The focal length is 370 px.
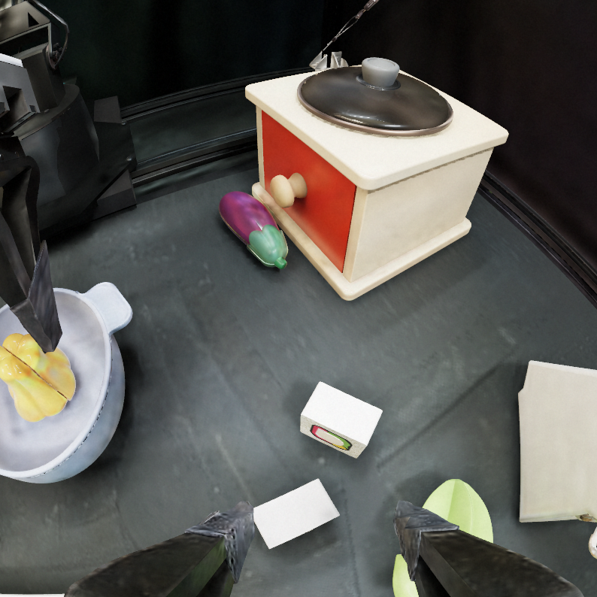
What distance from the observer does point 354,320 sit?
0.258 metres

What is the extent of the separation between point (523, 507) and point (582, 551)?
6.9 cm

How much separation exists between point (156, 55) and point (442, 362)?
1.650ft

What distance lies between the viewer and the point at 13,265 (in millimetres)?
109

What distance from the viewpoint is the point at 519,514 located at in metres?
0.172

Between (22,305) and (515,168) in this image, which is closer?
(22,305)

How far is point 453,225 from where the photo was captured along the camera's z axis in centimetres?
29.8

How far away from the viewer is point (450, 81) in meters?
0.338

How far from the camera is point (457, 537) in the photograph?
0.081m

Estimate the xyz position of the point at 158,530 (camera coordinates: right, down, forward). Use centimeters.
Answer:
(-8.3, 13.4, 17.3)

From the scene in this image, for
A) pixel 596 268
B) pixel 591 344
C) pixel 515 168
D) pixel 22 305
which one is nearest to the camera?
pixel 22 305

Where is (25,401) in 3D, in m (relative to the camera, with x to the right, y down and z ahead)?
(-0.169, 0.066, 0.179)

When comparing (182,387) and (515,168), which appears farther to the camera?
(515,168)

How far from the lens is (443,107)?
217 millimetres

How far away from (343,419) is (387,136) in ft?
0.544

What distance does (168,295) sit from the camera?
0.879 ft

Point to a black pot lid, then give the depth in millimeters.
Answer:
[368,100], 208 millimeters

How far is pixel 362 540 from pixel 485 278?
0.735ft

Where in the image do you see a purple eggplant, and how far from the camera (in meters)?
(275,250), 0.263 meters
